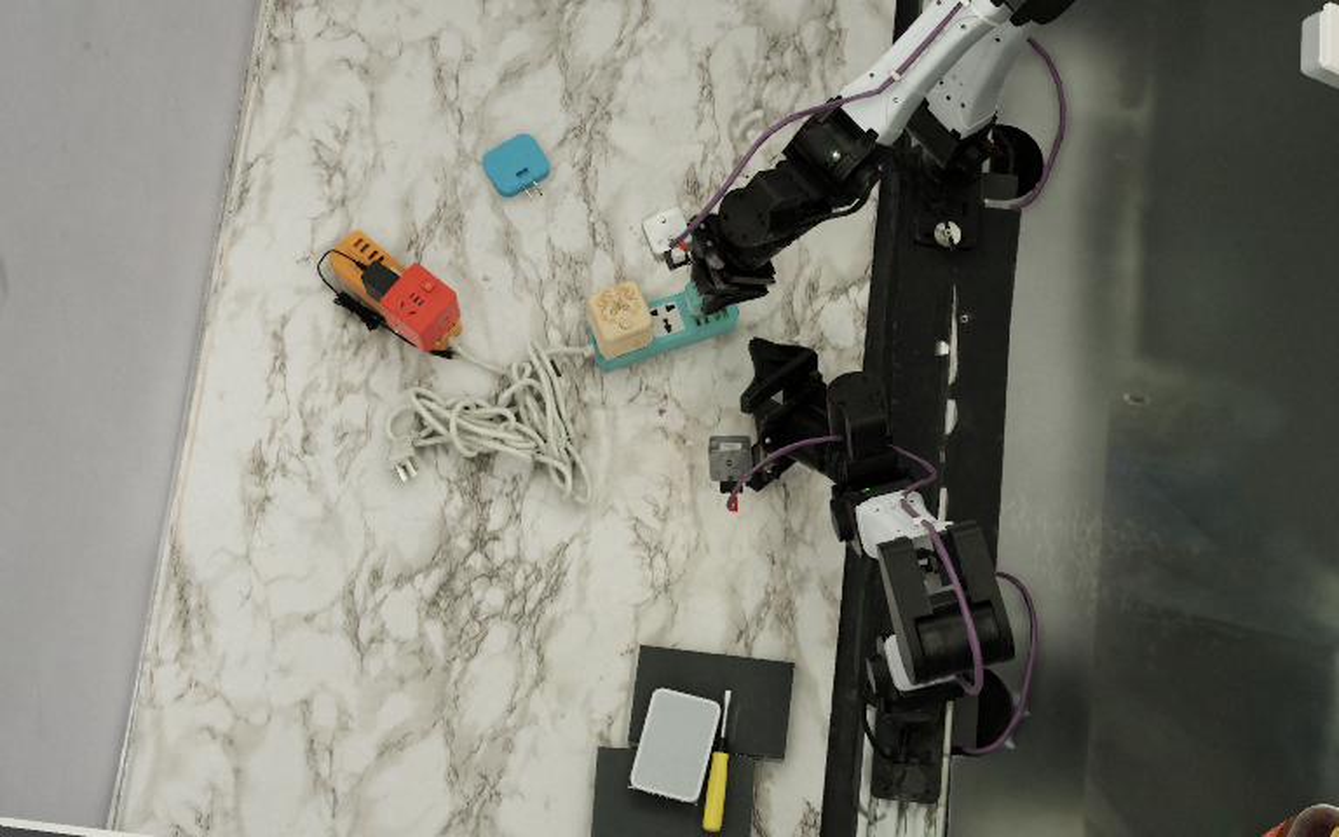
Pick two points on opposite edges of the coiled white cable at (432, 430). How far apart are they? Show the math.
Physical size ≈ 14.4 cm
Opposite edges: (387, 437), (515, 419)
Size in the image = √((515 - 387)² + (437 - 419)²) = 129 px
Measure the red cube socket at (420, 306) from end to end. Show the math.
Physical size ≈ 7.6 cm
Opposite edges: (395, 284), (447, 331)
Size in the image = √((447 - 395)² + (331 - 284)²) = 70 px
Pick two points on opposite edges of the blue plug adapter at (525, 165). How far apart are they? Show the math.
Physical size ≈ 6.6 cm
Opposite edges: (493, 184), (545, 155)
Size in the image = √((545 - 493)² + (184 - 155)²) = 60 px
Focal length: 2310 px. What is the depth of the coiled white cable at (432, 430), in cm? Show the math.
Distance from the camera = focal length · physical size / size in the image = 2310 · 14.4 / 129 = 257.9 cm
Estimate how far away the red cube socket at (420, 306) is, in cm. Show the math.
Distance from the camera = focal length · physical size / size in the image = 2310 · 7.6 / 70 = 250.8 cm
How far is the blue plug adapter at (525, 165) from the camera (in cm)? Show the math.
Distance from the camera = focal length · physical size / size in the image = 2310 · 6.6 / 60 = 254.1 cm
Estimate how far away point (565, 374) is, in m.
2.464
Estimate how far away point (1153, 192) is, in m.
2.541
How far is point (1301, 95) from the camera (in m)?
2.577
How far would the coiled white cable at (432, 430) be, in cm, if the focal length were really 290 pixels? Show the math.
Distance from the camera = focal length · physical size / size in the image = 290 · 14.4 / 129 = 32.4 cm
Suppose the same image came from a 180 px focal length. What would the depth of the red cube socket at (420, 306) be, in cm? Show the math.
Distance from the camera = focal length · physical size / size in the image = 180 · 7.6 / 70 = 19.5 cm
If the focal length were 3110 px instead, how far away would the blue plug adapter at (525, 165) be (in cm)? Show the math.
Distance from the camera = focal length · physical size / size in the image = 3110 · 6.6 / 60 = 342.1 cm
